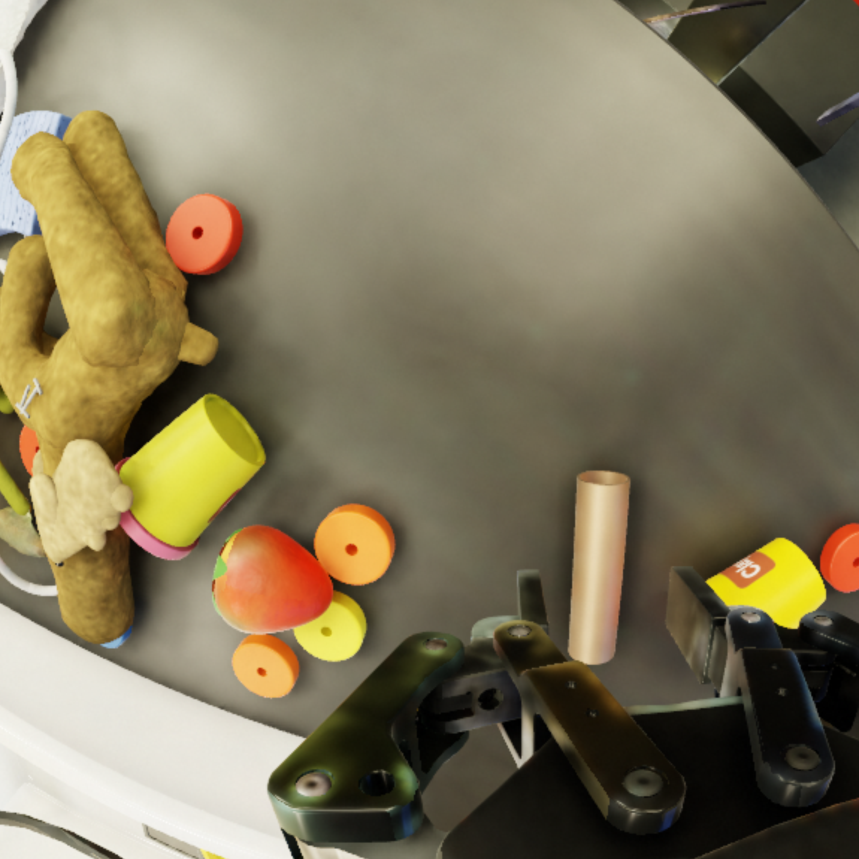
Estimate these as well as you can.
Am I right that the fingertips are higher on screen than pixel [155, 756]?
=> Yes.
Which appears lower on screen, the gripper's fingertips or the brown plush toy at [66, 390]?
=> The gripper's fingertips.
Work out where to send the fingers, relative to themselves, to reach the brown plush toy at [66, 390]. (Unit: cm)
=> Left by 19.8 cm; up by 7.2 cm; forward by 0.7 cm.
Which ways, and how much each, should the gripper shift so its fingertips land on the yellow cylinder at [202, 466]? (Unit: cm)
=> Left by 14.4 cm; up by 3.9 cm; forward by 2.3 cm.
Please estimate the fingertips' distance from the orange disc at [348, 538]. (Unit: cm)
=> About 10.9 cm.
